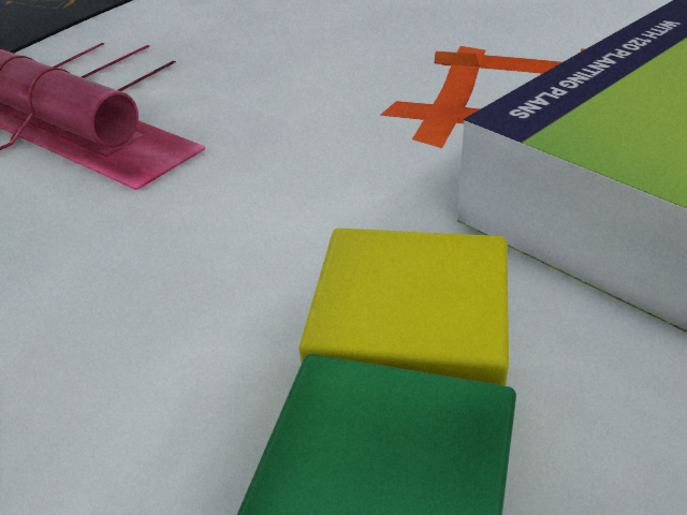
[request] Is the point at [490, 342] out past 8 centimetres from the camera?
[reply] yes
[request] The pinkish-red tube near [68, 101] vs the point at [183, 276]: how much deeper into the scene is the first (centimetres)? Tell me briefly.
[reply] Roughly 6.7 centimetres.
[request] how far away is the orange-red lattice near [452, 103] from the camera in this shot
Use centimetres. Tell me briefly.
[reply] 37.2 centimetres or so.
